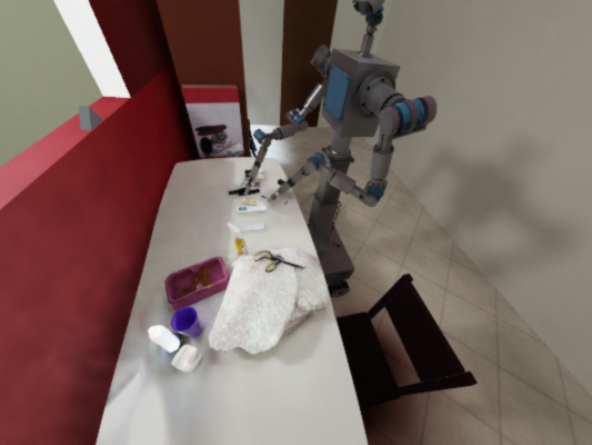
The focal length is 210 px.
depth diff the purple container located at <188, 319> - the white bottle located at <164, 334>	13 centimetres
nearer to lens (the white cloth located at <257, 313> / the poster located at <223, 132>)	the white cloth
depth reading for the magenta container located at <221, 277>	102 centimetres
